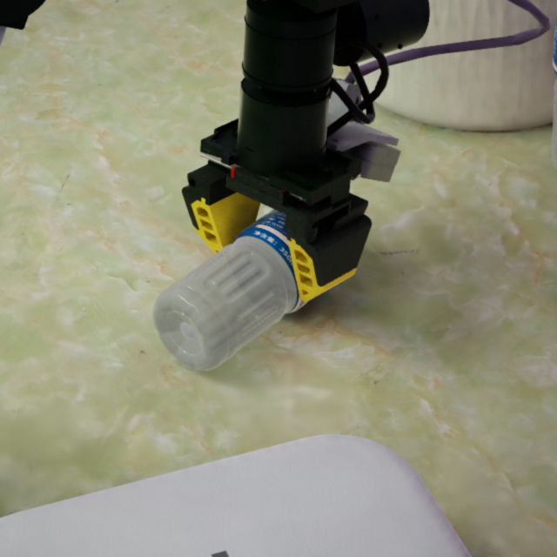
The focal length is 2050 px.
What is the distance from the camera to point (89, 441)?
50.83 inches

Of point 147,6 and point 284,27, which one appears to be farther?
point 147,6

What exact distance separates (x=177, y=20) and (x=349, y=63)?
41.6 centimetres

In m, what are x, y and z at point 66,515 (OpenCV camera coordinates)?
(-0.115, 0.129, 1.111)

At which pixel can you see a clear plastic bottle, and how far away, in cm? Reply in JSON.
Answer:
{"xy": [249, 282], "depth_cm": 132.7}

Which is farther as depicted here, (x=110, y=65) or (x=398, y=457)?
(x=110, y=65)

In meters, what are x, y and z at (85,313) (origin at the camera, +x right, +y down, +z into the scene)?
(-0.131, 0.024, 1.395)

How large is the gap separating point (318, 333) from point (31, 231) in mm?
241

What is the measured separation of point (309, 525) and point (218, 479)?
63mm

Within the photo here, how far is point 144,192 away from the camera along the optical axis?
150.7 cm

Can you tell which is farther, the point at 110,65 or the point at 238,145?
the point at 110,65

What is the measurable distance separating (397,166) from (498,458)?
0.326 m

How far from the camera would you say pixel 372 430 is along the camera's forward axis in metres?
1.289

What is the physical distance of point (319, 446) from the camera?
114.8 centimetres

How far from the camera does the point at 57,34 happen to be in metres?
1.695

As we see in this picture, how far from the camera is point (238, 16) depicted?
1707mm

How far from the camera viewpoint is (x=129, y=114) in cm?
159.3

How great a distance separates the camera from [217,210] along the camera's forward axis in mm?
1360
